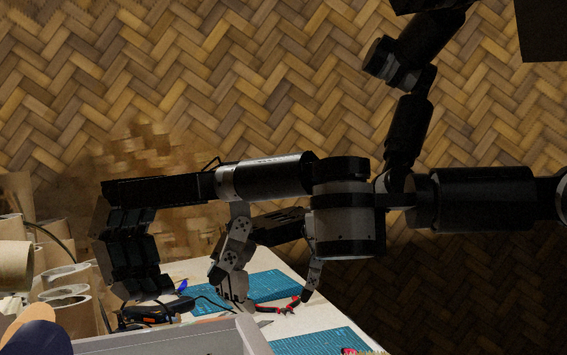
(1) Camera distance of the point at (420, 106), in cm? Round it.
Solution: 230 cm
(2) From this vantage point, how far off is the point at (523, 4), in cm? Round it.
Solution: 177 cm
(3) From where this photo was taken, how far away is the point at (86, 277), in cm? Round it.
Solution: 197 cm
